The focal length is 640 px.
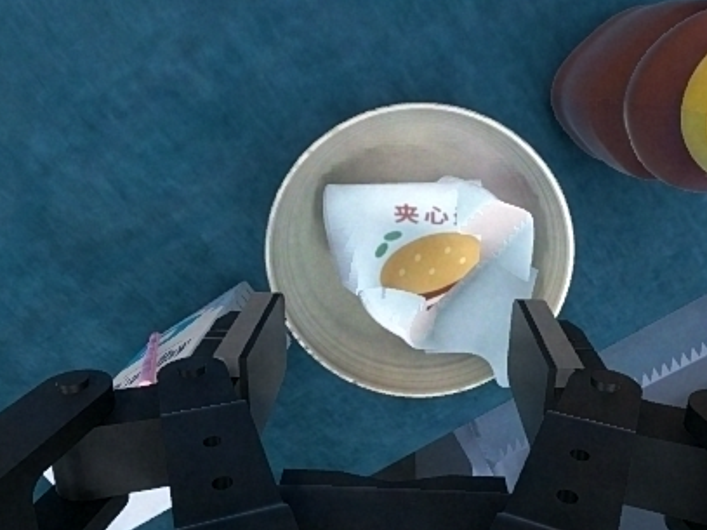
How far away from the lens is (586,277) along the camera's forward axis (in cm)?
29.8

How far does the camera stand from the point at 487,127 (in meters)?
0.231

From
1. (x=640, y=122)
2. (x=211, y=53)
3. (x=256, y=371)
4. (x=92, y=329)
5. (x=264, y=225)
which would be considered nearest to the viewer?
(x=256, y=371)

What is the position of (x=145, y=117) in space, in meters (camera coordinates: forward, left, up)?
(0.292, 0.094, 0.066)

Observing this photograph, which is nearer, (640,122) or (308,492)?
(308,492)

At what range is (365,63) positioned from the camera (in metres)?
0.277

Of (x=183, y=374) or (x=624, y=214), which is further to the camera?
(x=624, y=214)

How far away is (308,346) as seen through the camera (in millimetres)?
259

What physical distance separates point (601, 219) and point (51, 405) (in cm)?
25.1

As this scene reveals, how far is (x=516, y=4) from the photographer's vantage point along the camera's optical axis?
0.264 meters

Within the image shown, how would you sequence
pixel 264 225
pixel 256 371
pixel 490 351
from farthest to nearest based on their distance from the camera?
pixel 264 225
pixel 490 351
pixel 256 371

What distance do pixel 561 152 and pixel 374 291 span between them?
105 millimetres

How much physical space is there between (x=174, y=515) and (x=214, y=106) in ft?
0.792

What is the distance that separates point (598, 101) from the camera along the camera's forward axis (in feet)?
0.689

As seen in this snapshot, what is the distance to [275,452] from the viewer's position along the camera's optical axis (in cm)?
34.3

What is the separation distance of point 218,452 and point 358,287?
7.24 inches

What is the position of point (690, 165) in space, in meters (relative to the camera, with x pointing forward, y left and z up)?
(0.172, -0.092, 0.027)

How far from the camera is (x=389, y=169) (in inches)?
11.05

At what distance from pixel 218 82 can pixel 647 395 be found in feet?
1.274

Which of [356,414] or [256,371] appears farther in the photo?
[356,414]

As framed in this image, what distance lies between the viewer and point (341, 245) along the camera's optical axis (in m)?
0.263

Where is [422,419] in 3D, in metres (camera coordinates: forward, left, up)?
(0.329, -0.036, -0.081)

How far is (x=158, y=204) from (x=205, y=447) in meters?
0.238
